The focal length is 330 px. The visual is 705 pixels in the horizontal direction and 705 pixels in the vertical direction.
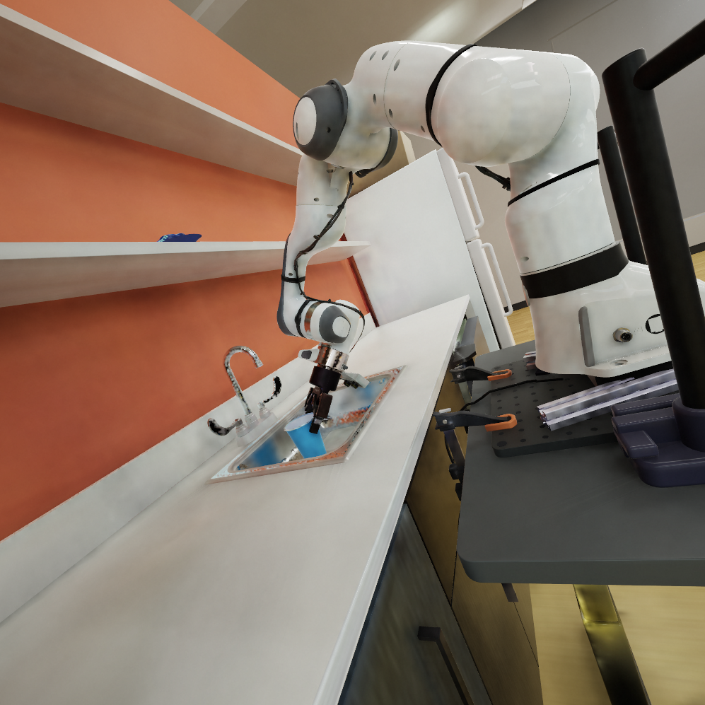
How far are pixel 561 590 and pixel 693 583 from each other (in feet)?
3.58

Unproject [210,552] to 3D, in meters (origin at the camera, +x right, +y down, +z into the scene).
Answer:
(-0.195, 0.275, 0.454)

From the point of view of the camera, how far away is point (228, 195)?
1.29 meters

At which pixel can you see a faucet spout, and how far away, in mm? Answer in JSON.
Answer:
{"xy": [227, 372], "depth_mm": 900}

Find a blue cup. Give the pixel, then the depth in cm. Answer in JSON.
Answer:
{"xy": [317, 447], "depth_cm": 84.3}

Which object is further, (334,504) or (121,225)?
(121,225)

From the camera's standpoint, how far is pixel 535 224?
413 mm

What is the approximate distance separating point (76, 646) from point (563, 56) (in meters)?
0.88

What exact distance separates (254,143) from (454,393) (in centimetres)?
116.7

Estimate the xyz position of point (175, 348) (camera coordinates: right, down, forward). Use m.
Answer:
(-0.482, -0.009, 0.908)

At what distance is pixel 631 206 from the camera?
0.62 meters

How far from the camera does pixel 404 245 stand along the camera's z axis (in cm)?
200.8

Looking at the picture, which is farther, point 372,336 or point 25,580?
point 372,336

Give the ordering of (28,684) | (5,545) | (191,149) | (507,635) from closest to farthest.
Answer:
(28,684)
(5,545)
(507,635)
(191,149)

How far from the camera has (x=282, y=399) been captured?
119.9cm

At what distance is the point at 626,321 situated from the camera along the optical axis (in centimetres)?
39.6

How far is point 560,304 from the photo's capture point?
0.42 metres

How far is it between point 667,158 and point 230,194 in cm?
136.3

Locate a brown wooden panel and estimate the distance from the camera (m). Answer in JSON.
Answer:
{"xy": [526, 616], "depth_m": 0.851}

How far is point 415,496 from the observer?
465 millimetres
